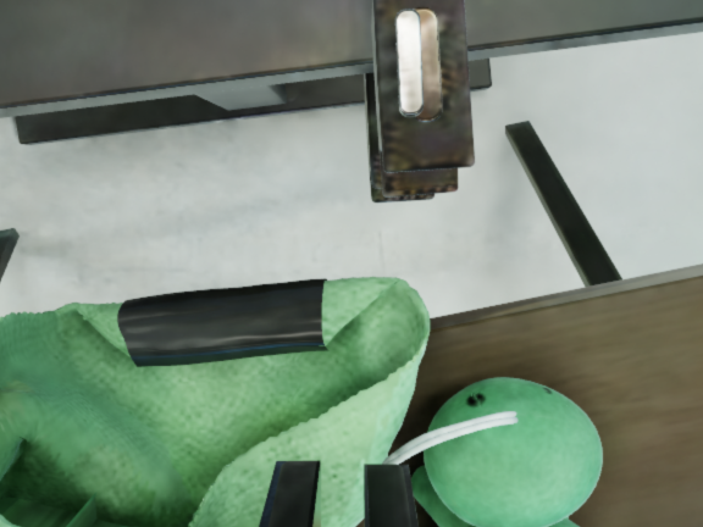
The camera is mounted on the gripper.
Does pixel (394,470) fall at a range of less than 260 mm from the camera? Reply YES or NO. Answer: YES
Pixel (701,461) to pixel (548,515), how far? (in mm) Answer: ~56 mm
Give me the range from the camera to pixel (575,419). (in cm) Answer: ~15.6 cm
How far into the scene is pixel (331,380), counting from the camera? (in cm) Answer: ~16.9 cm
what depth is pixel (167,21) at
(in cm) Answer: ~16.5 cm
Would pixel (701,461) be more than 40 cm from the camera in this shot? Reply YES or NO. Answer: NO
